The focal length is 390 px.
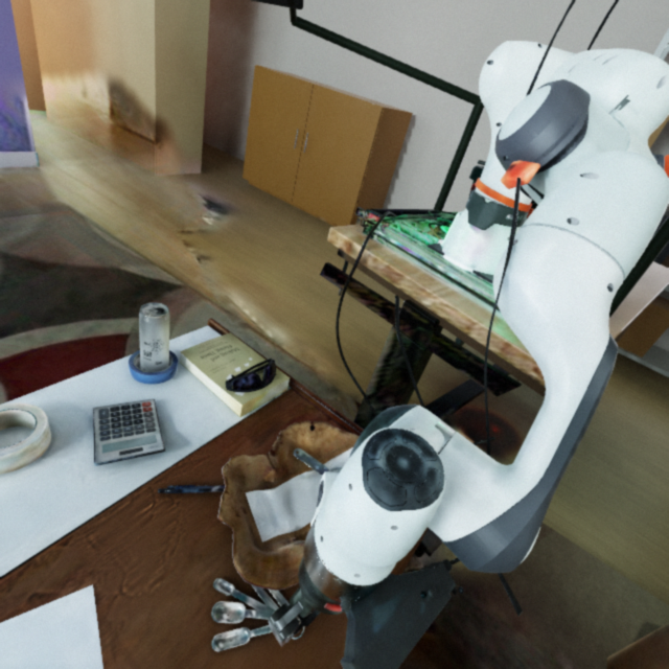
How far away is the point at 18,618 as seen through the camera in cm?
46.6

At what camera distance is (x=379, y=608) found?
384 mm

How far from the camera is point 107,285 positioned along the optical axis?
1720 millimetres

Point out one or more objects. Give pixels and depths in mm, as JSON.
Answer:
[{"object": "yellow paperback book", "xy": [206, 356], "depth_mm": 871}, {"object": "cream tape roll", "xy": [40, 436], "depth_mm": 614}, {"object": "silver can", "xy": [153, 333], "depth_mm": 763}, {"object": "silver calculator", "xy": [142, 428], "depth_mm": 701}]

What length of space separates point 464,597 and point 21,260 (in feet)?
6.893

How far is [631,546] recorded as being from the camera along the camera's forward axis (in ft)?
4.253

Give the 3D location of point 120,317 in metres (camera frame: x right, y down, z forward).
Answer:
(-0.859, -0.069, 1.573)

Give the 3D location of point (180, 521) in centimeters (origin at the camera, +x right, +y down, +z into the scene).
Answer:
(-23.8, 28.8, 60.4)

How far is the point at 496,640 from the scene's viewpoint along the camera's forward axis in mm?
951

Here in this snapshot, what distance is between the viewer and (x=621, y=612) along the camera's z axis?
108.8 cm

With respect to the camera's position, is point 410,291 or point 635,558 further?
point 635,558

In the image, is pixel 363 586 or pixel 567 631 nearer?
pixel 363 586

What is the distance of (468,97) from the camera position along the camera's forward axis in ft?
3.454

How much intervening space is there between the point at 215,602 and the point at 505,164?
2.210 ft

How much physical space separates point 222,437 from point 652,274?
1.462 m

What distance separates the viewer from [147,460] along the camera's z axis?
670 mm

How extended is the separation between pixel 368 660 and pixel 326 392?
116.7 centimetres

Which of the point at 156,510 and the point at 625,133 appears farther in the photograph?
the point at 156,510
